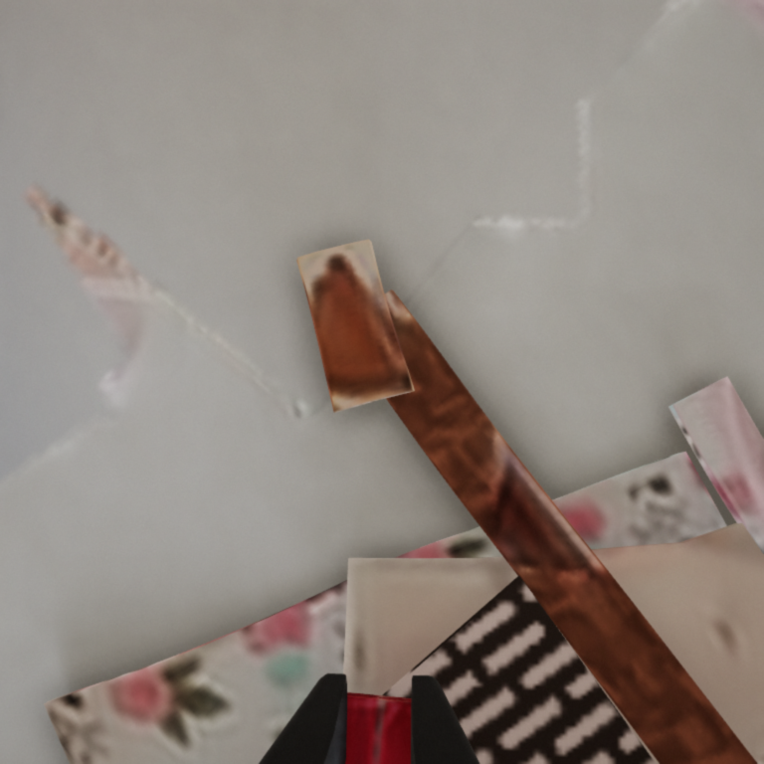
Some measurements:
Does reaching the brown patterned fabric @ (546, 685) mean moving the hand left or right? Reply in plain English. The brown patterned fabric @ (546, 685) is positioned to the gripper's right.
